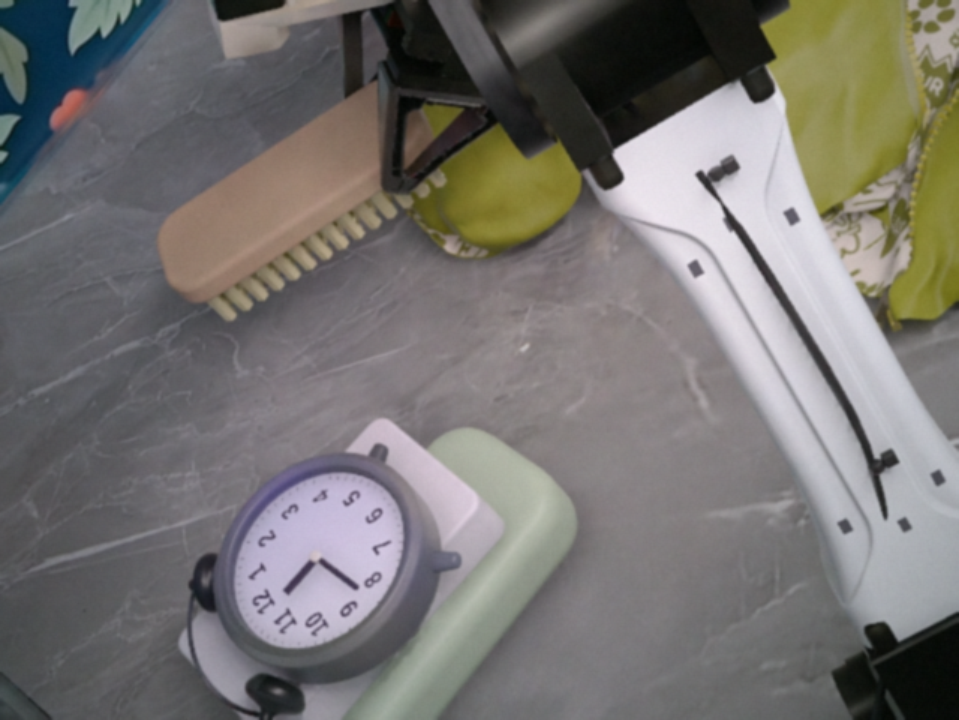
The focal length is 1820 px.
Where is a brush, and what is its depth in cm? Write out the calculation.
Position in the image: (282, 183)
Edge pixels: (256, 157), (323, 259)
Apparent size = √((323 - 256)² + (259 - 157)²) = 122 px
True size ≈ 6.0 cm
Depth = focal length × true size / apparent size = 1820 × 6.0 / 122 = 89.5 cm
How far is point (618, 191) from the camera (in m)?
0.542
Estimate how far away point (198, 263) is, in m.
0.888
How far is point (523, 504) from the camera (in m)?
0.846
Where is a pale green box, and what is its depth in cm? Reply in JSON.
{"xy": [534, 552], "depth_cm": 84.2}
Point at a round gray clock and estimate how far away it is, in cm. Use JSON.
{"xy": [328, 603], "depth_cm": 79.3}
